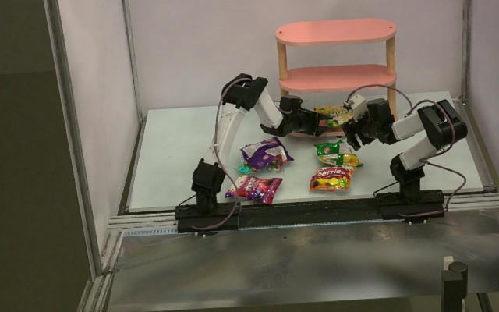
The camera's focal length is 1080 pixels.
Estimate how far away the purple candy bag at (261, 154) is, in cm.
369.2
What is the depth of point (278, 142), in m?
3.584
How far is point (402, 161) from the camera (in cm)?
316.4
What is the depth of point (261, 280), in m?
2.976
